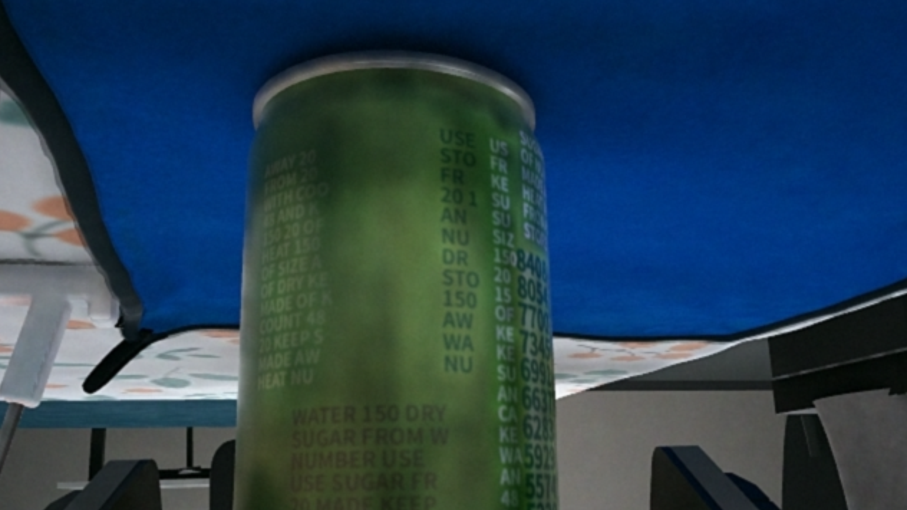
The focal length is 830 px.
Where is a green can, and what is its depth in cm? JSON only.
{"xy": [373, 443], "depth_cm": 12.1}
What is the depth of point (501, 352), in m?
0.131
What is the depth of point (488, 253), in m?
0.133
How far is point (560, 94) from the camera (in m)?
0.156
